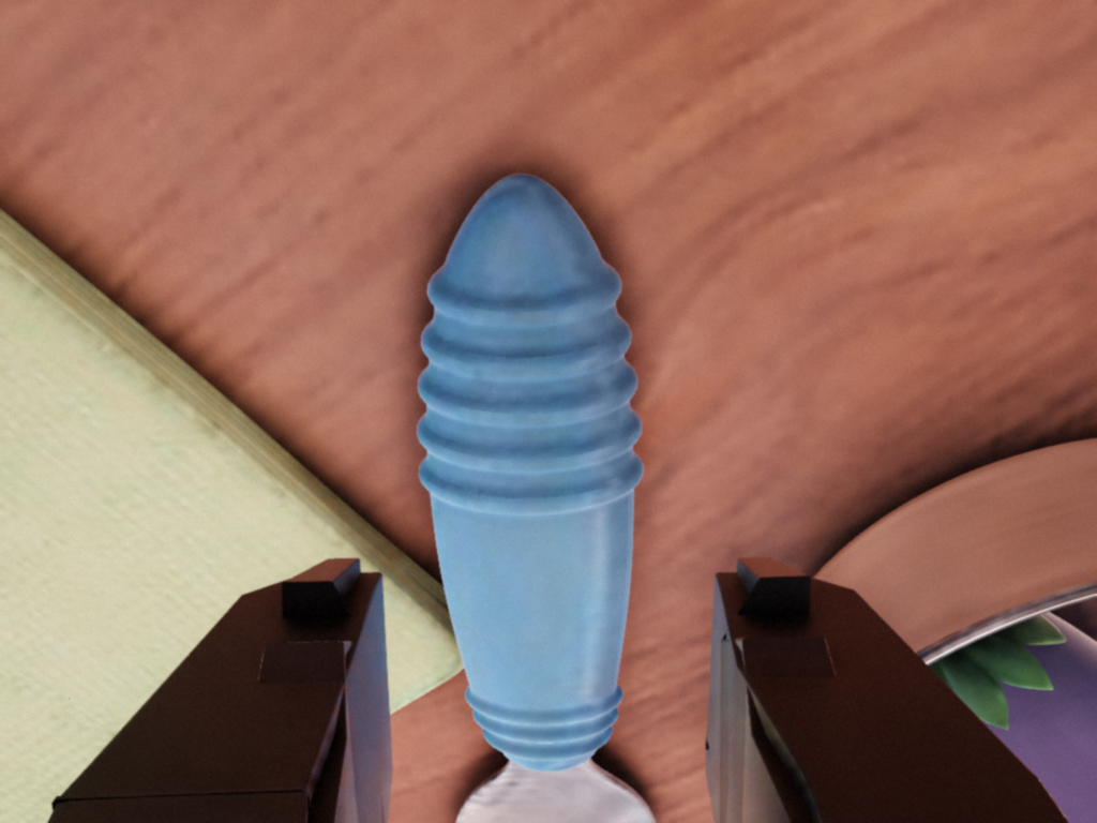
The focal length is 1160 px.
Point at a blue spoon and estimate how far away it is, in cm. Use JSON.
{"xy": [514, 287], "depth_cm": 11.5}
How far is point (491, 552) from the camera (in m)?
0.127
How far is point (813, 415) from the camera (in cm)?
13.7
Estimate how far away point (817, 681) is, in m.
0.082
